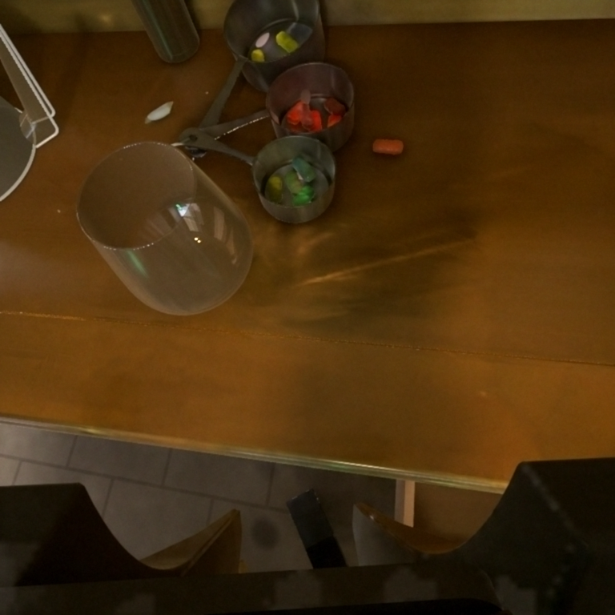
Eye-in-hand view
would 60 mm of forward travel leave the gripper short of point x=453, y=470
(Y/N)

Y

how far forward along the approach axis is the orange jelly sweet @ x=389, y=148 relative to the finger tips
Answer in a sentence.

The along-axis distance from the fingertips to the orange jelly sweet @ x=389, y=148 works out to 255 mm.

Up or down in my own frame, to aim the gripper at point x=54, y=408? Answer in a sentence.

In the gripper frame, the vertical direction toward point x=54, y=408 is down.

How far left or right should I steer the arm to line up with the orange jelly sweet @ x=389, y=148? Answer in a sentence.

Measured sideways from the fingers, the position of the orange jelly sweet @ x=389, y=148 is 84 mm to the right.

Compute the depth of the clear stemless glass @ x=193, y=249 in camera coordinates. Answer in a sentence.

The depth of the clear stemless glass is 236 mm.

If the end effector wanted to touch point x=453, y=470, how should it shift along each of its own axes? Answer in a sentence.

The hand-frame displacement from the fingertips to point x=453, y=470 is 101 mm to the right, 78 mm down and 89 mm forward.

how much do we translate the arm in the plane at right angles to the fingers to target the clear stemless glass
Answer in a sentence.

Depth aside, aligning with the clear stemless glass needs a move of 53 mm to the left and 57 mm up.

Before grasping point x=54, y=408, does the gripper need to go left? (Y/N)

Y

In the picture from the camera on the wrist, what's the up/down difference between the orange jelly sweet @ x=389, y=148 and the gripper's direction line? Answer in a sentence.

Viewed through the wrist-mounted camera, the orange jelly sweet @ x=389, y=148 is displaced vertically from the gripper's boresight by 99 mm up.

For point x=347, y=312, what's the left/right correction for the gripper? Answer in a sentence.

The arm's lateral step to align the jaws with point x=347, y=312 is 43 mm to the right.

